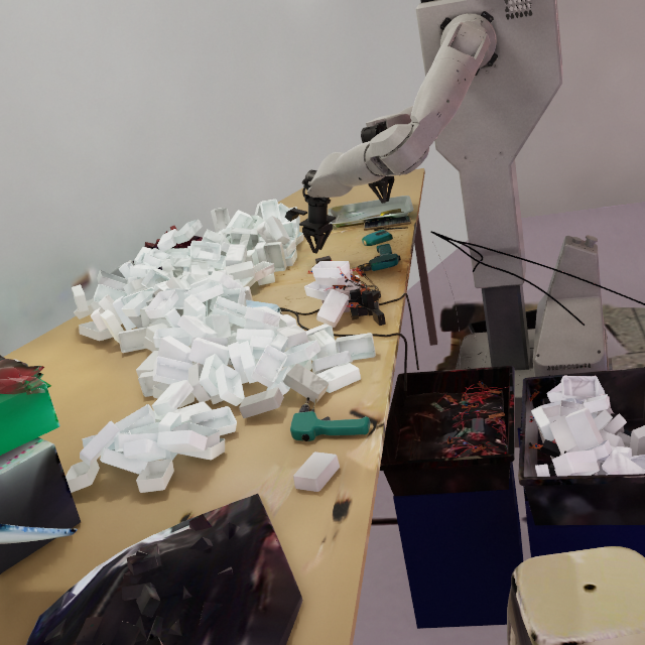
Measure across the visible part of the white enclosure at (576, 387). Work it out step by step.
Real span ≈ 9.7 cm
Endpoints: (561, 387), (598, 387)
Span in the image = 598 - 561 = 37 px
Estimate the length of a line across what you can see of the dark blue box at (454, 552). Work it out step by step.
Real span ≈ 29.5 cm
Endpoints: (405, 562), (521, 540)
Span in the image = sqrt((521 - 405)^2 + (562 - 540)^2) = 118 px
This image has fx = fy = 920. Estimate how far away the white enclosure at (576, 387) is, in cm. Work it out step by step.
Distance = focal length * real span / span in the image = 920 * 9.7 / 37 = 241.2 cm
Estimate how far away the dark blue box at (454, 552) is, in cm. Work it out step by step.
Distance = focal length * real span / span in the image = 920 * 29.5 / 118 = 230.0 cm
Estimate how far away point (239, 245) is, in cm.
280.0
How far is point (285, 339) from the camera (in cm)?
214.3
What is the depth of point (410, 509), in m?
2.25
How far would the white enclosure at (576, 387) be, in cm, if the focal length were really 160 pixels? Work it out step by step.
Distance = focal length * real span / span in the image = 160 * 9.7 / 37 = 41.9 cm
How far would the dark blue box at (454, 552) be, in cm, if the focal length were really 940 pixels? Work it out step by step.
Distance = focal length * real span / span in the image = 940 * 29.5 / 118 = 235.0 cm
